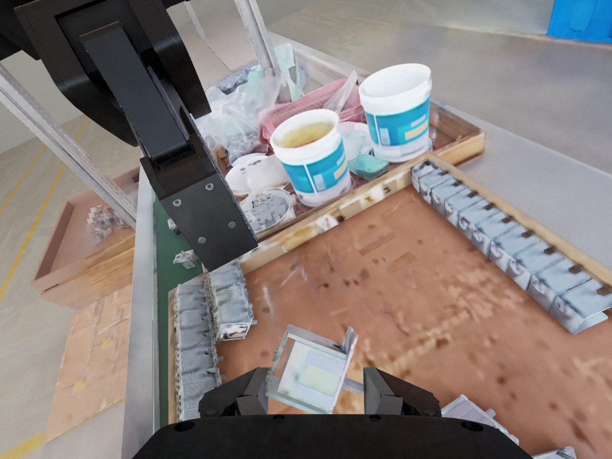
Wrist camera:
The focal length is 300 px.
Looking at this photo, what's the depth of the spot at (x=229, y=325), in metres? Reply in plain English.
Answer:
0.330 metres, roughly.
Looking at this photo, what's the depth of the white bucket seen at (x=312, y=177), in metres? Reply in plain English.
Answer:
0.515 metres, roughly.
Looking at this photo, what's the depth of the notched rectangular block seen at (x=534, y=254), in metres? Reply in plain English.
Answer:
0.268 metres, roughly.
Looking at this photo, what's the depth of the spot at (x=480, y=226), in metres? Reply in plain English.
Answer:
0.305 metres, roughly.
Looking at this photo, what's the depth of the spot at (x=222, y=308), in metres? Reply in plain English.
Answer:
0.339 metres, roughly.
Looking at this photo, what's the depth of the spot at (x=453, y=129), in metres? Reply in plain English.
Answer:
0.595 metres, roughly.
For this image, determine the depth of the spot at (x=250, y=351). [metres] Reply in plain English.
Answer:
Depth: 0.340 metres.
